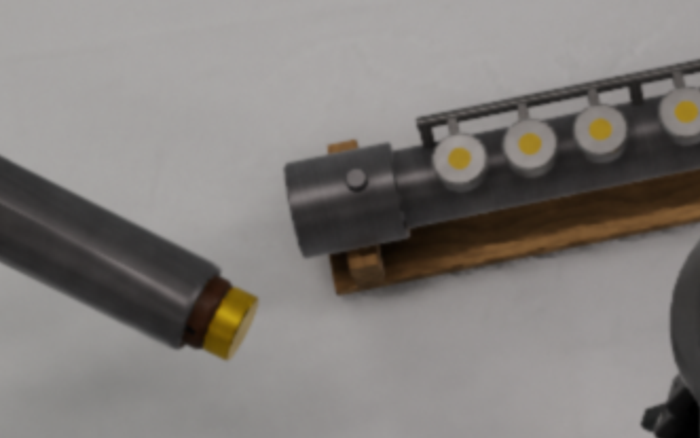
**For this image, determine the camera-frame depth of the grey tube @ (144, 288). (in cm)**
79.3 centimetres.

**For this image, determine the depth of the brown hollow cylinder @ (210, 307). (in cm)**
79.4 centimetres.

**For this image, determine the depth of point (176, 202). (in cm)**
100.6 centimetres.

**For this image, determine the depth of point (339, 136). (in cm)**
100.6 centimetres.

